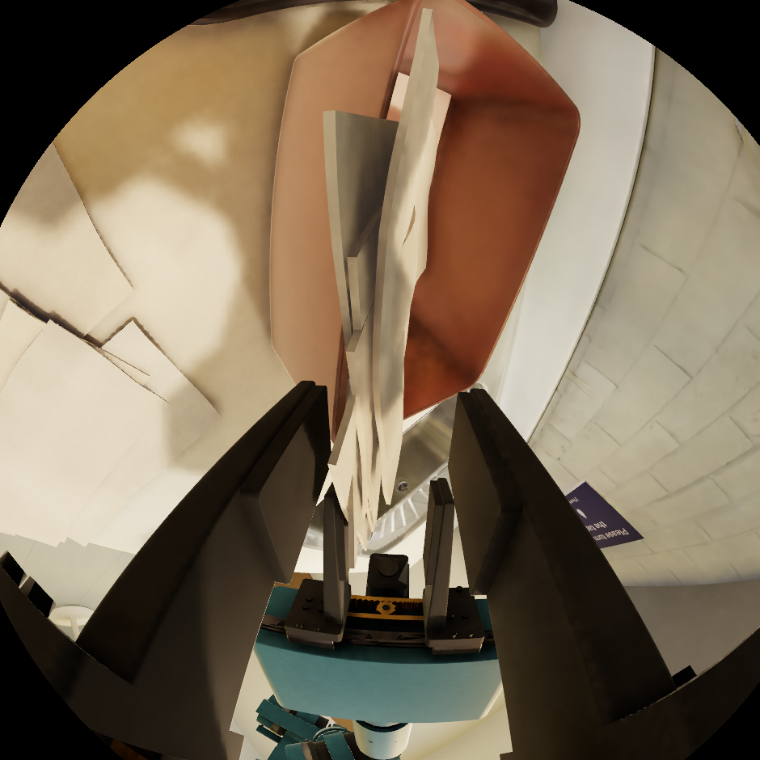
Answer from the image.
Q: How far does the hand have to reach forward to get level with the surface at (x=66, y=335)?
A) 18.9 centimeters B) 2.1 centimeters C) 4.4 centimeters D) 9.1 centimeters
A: B
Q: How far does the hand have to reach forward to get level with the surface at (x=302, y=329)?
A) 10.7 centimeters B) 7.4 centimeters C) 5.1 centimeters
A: B
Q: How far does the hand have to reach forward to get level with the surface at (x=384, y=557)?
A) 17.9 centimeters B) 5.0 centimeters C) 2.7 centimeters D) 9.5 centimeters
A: B
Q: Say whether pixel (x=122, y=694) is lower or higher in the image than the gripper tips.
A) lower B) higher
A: A
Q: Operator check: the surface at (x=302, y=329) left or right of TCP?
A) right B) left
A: B
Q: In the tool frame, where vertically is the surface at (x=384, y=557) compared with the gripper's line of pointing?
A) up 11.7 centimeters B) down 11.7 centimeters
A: B
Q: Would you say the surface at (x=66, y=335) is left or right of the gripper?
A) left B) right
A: A
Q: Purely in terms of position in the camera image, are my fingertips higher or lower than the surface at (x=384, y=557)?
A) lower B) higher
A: B
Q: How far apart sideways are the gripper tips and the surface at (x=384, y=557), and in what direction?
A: left 0.9 centimeters
